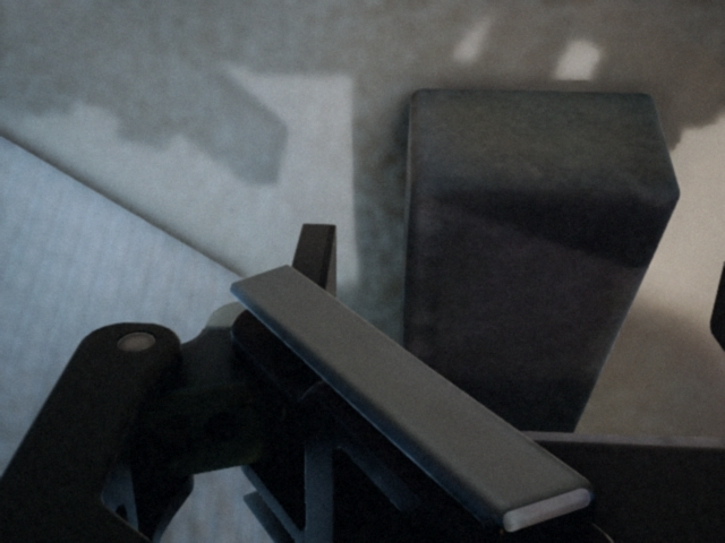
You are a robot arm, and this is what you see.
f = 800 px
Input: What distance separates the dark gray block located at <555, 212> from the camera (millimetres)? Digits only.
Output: 147
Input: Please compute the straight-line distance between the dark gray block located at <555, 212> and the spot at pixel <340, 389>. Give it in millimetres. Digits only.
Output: 73
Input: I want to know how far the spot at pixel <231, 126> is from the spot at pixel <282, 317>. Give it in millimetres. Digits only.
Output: 81
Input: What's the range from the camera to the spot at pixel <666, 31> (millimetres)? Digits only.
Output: 151
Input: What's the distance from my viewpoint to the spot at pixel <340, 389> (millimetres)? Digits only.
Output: 90
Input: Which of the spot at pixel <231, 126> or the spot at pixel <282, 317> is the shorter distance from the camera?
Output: spot at pixel <282, 317>
